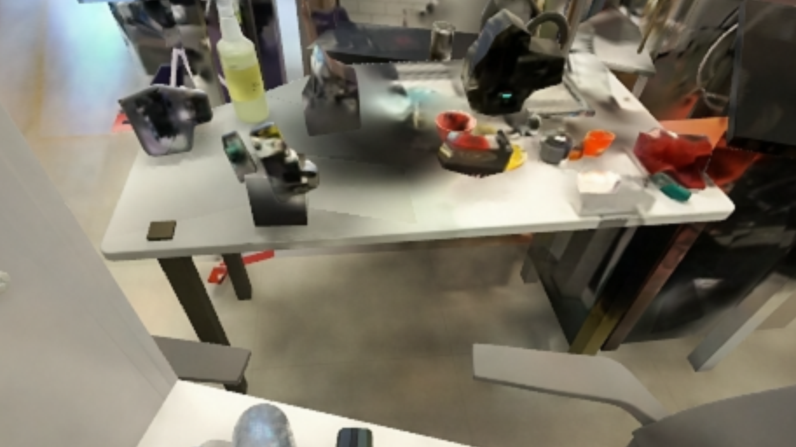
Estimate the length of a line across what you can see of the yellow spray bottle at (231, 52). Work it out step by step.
Physical size: about 7.9 cm
Opposite edges: (218, 56), (254, 47)
Size in the image = sqrt((254 - 218)^2 + (56 - 47)^2) = 37 px
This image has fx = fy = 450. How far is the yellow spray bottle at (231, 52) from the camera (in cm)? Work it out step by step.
Depth = focal length * physical size / size in the image = 450 * 7.9 / 37 = 96.1 cm
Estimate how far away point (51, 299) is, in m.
0.21
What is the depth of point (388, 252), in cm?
164.6
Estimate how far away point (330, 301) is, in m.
1.50
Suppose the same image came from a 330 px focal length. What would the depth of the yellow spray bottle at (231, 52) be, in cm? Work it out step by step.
Depth = focal length * physical size / size in the image = 330 * 7.9 / 37 = 70.5 cm
